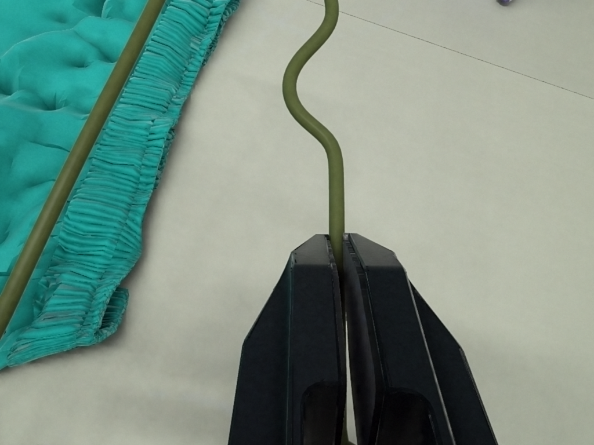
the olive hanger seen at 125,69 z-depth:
11.7 cm
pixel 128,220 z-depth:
19.4 cm
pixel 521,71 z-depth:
30.2 cm
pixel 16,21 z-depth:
23.0 cm
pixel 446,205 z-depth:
24.2 cm
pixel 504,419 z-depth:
19.6 cm
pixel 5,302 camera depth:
10.2 cm
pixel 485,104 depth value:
28.2 cm
